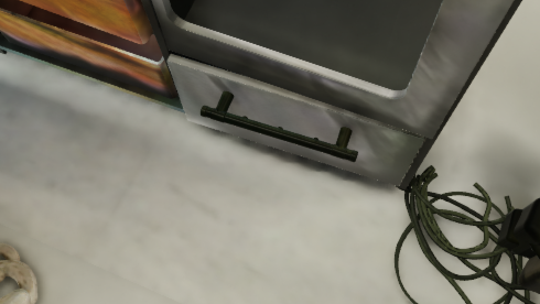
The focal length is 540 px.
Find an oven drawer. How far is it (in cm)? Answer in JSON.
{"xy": [320, 131], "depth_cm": 71.3}
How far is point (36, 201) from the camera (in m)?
0.799
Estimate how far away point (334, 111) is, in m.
0.654
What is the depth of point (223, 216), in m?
0.803
